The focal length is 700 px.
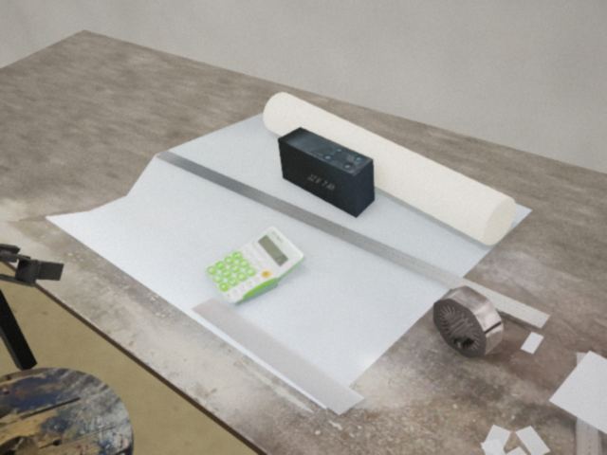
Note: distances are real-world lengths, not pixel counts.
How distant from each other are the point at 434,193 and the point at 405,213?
0.308 feet

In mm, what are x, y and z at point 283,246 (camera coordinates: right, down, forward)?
(-35, 33, 1199)

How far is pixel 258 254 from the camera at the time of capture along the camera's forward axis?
121.1 centimetres

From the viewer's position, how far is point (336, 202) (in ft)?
4.358

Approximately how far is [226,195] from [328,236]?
0.253 meters

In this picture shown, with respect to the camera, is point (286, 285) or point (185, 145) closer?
point (286, 285)

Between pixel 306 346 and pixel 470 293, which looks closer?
pixel 470 293

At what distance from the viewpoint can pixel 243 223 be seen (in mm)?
1325

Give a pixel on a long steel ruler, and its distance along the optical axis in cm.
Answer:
(239, 187), 141.4 cm

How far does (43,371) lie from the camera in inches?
54.30

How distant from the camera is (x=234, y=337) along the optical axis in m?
1.090

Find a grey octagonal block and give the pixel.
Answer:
(482, 318)

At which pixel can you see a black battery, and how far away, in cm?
(323,158), 130.0 cm

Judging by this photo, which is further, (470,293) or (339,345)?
(339,345)

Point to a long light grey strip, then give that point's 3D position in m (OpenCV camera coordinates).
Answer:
[242, 329], at (-0.097, 0.161, 1.103)

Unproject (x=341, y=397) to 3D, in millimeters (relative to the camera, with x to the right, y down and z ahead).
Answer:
(54, 240, 981)

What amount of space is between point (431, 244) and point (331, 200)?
219 mm

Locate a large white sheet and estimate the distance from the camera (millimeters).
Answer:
(159,240), 1307 millimeters

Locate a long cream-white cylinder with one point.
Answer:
(461, 199)

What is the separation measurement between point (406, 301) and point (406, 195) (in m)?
0.236

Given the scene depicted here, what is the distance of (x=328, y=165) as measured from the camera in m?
1.287

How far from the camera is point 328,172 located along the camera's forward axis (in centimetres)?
129.8

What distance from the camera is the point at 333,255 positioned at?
1.227 metres
